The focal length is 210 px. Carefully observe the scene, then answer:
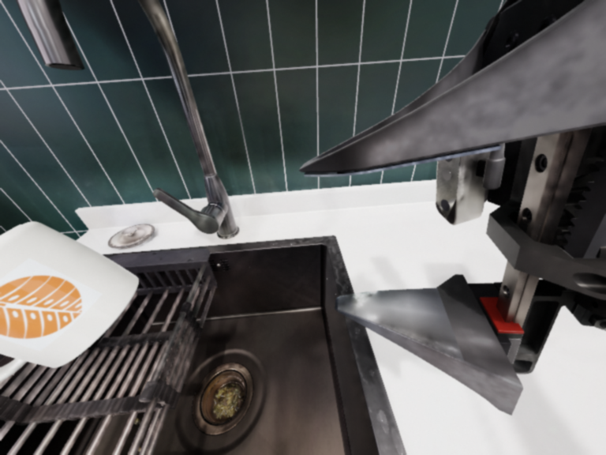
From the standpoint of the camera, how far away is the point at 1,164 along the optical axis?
0.437 metres

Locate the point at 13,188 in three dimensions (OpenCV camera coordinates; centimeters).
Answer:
(-63.2, -8.5, 46.6)

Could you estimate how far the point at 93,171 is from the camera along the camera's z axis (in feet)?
1.504

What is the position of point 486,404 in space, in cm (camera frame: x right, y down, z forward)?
(18.7, 18.1, 21.8)

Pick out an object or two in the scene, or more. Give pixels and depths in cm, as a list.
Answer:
- sink plug (133, 237): 47.0 cm
- white mug (76, 280): 16.5 cm
- faucet handle (210, 215): 37.7 cm

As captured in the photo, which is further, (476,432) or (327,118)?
(327,118)

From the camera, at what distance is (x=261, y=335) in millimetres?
504

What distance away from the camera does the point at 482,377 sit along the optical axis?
92 mm

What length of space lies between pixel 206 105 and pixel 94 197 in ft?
1.151

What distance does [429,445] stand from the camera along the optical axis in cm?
19.6

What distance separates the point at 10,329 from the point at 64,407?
0.258 meters

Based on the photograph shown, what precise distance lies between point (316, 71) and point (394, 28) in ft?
0.473

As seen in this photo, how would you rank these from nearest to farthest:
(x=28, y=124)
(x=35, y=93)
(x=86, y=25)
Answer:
(x=86, y=25)
(x=35, y=93)
(x=28, y=124)

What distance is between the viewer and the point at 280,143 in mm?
454

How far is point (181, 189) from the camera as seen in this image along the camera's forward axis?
496mm

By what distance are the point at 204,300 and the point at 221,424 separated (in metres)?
0.236

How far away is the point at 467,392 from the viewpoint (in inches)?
8.91

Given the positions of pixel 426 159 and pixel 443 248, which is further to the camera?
pixel 443 248
